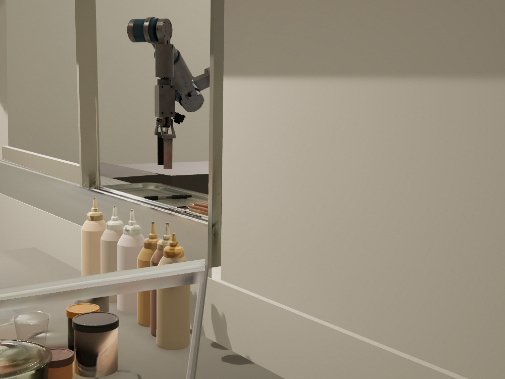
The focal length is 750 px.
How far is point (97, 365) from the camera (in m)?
1.115
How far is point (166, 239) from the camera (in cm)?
129.4
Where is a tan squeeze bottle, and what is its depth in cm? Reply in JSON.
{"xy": [178, 318], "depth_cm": 123.1}
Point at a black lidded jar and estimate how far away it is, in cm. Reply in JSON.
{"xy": [96, 353], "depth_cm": 111.3}
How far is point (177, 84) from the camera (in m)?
2.061
